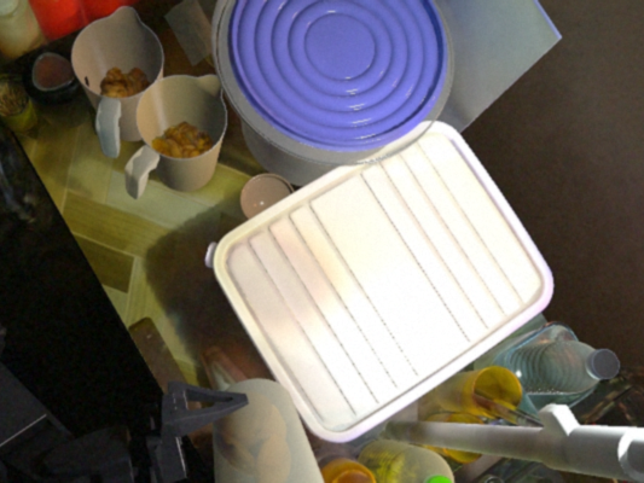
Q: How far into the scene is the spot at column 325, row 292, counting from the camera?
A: Close to 0.868 meters.
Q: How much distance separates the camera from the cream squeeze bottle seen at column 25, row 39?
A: The camera is 0.884 meters from the cream squeeze bottle seen at column 25, row 39.
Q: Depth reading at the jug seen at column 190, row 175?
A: About 0.915 meters.
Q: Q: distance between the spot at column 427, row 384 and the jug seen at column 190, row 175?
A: approx 0.399 meters
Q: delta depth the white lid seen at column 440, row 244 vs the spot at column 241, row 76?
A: Depth difference is 0.121 meters.
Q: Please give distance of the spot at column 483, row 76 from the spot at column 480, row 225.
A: roughly 0.188 meters
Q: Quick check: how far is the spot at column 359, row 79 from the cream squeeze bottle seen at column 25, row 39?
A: I'd say 0.427 meters.
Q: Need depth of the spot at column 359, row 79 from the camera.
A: Looks like 0.819 meters.
